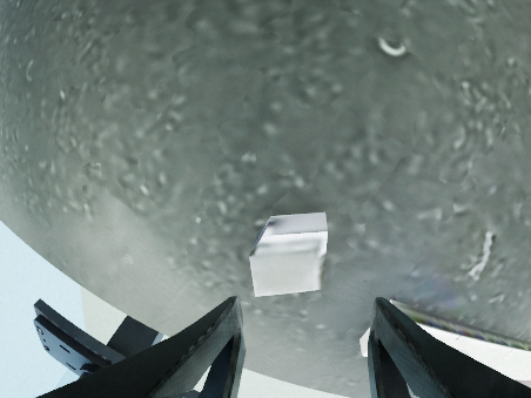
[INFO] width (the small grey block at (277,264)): 3.3 cm.
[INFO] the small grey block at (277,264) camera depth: 11.6 cm.
